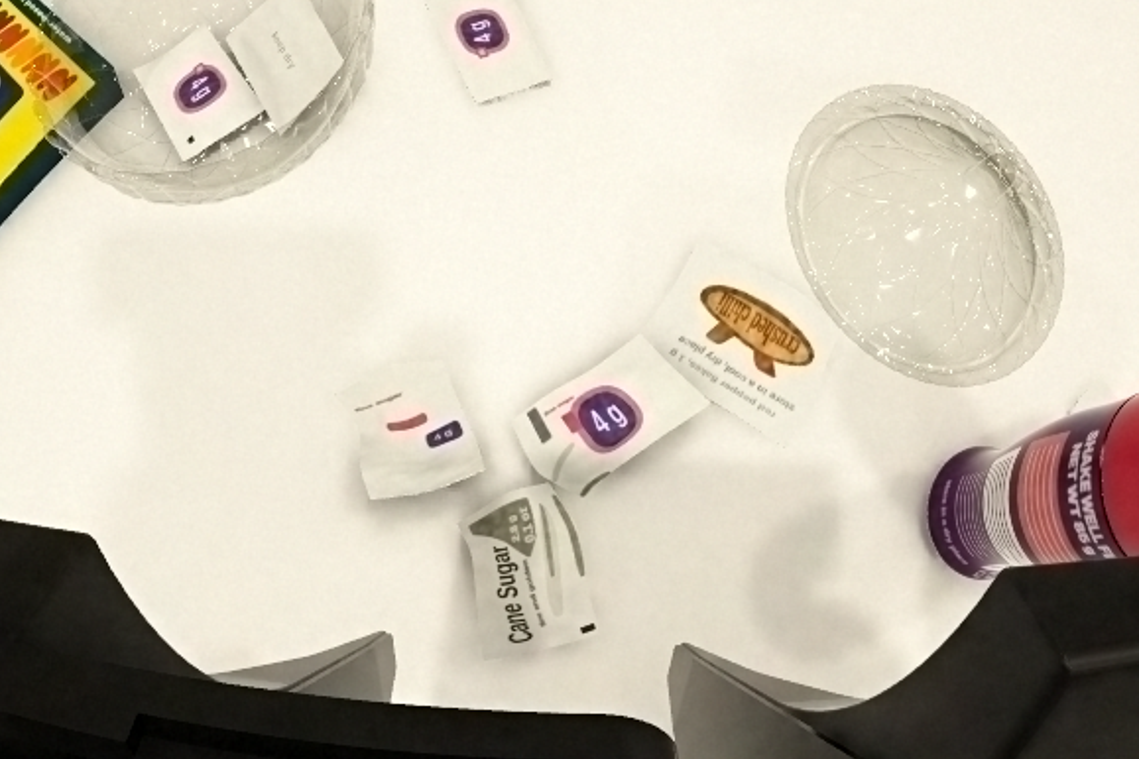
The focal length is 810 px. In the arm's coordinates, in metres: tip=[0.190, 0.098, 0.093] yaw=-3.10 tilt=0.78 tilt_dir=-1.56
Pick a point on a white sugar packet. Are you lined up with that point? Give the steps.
White sugar packet: pixel (545, 612)
Going straight down, the gripper lands at: (522, 622)
Offset right in the image ≈ 0.007 m
Offset up in the image ≈ 0.004 m
Image right, in the arm's axes = (cos(yaw), sin(yaw)) = (cos(-3.10), sin(-3.10)) = (-0.999, -0.042)
Image up, in the arm's axes = (-sin(yaw), cos(yaw)) = (0.042, -0.999)
Move = offset right × image right + offset up × image up = 0.007 × (-0.999, -0.042) + 0.004 × (0.042, -0.999) = (-0.007, -0.004) m
Target = tip + move = (0.190, 0.098) + (-0.007, -0.004) = (0.183, 0.094) m
Distance to move = √((-0.007)² + (-0.004)²) = 0.008 m
Lined up (within 0.02 m)? 0.008 < 0.02, so yes
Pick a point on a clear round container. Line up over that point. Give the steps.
Clear round container: pixel (899, 254)
Going straight down, the gripper lands at: (522, 622)
Offset right in the image ≈ 0.123 m
Offset up in the image ≈ 0.123 m
Image right, in the arm's axes = (cos(yaw), sin(yaw)) = (cos(-3.10), sin(-3.10)) = (-0.999, -0.042)
Image up, in the arm's axes = (-sin(yaw), cos(yaw)) = (0.042, -0.999)
Move = offset right × image right + offset up × image up = 0.123 × (-0.999, -0.042) + 0.123 × (0.042, -0.999) = (-0.118, -0.128) m
Target = tip + move = (0.190, 0.098) + (-0.118, -0.128) = (0.072, -0.030) m
Distance to move = √((-0.118)² + (-0.128)²) = 0.174 m
Lined up before moving (within 0.02 m)? 0.174 ≥ 0.02, so no
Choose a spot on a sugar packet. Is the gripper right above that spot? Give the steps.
Sugar packet: pixel (636, 394)
Going straight down, the gripper lands at: (522, 622)
Offset right in the image ≈ 0.033 m
Offset up in the image ≈ 0.073 m
Image right, in the arm's axes = (cos(yaw), sin(yaw)) = (cos(-3.10), sin(-3.10)) = (-0.999, -0.042)
Image up, in the arm's axes = (-sin(yaw), cos(yaw)) = (0.042, -0.999)
Move = offset right × image right + offset up × image up = 0.033 × (-0.999, -0.042) + 0.073 × (0.042, -0.999) = (-0.030, -0.074) m
Target = tip + move = (0.190, 0.098) + (-0.030, -0.074) = (0.160, 0.024) m
Distance to move = √((-0.030)² + (-0.074)²) = 0.080 m
Lined up (within 0.02 m)? 0.080 ≥ 0.02, so no
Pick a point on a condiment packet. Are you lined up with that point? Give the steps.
Condiment packet: pixel (752, 362)
Going straight down, the gripper lands at: (522, 622)
Offset right in the image ≈ 0.075 m
Offset up in the image ≈ 0.088 m
Image right, in the arm's axes = (cos(yaw), sin(yaw)) = (cos(-3.10), sin(-3.10)) = (-0.999, -0.042)
Image up, in the arm's axes = (-sin(yaw), cos(yaw)) = (0.042, -0.999)
Move = offset right × image right + offset up × image up = 0.075 × (-0.999, -0.042) + 0.088 × (0.042, -0.999) = (-0.071, -0.091) m
Target = tip + move = (0.190, 0.098) + (-0.071, -0.091) = (0.119, 0.007) m
Distance to move = √((-0.071)² + (-0.091)²) = 0.115 m
Lined up (within 0.02 m)? 0.115 ≥ 0.02, so no
